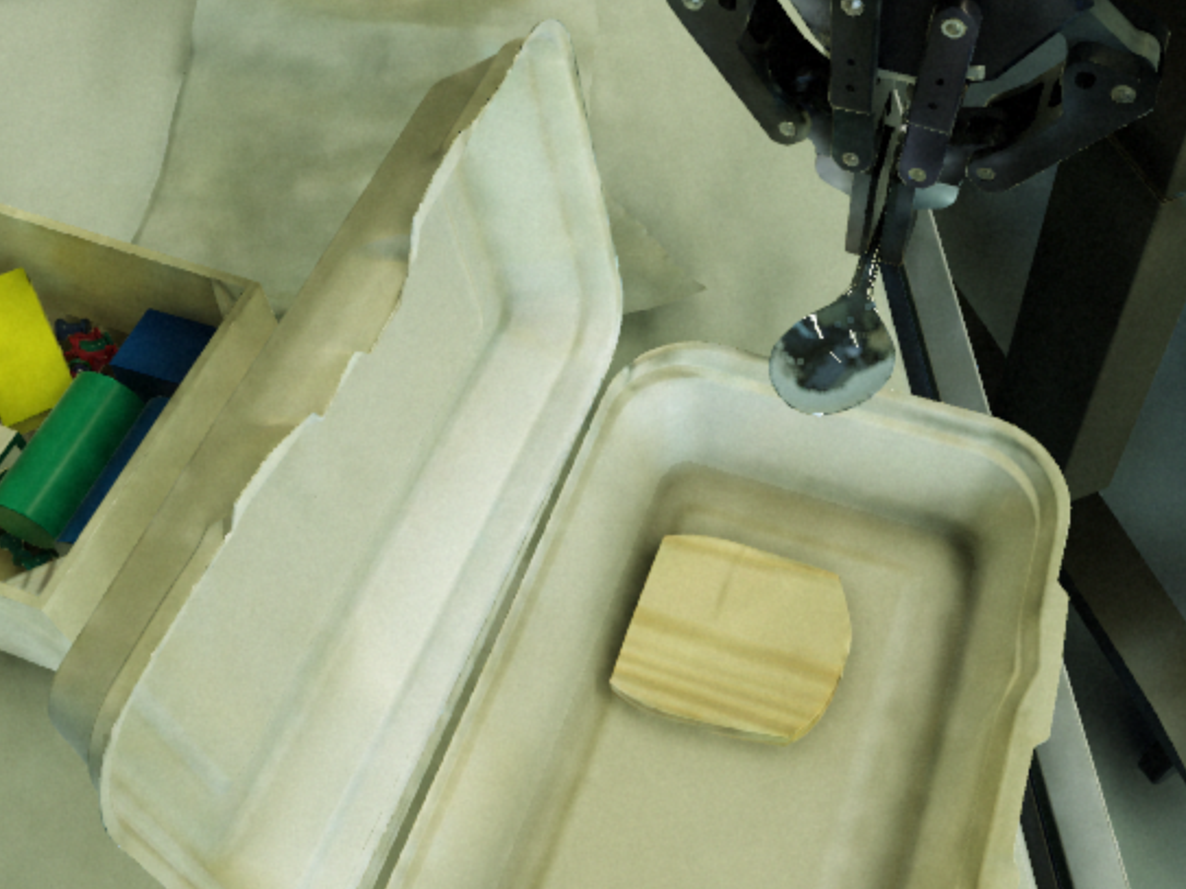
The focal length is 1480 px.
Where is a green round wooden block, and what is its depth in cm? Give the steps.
Position in the image: (86, 437)
Opposite edges: (13, 534), (116, 380)
Size in pixels = sqrt((116 - 13)**2 + (534 - 380)**2) = 185 px
Actual size ~ 6.1 cm
Depth = focal length * actual size / size in pixels = 1480 * 6.1 / 185 = 48.8 cm
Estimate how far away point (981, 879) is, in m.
0.396
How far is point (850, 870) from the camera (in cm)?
44.4
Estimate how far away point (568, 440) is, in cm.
46.7
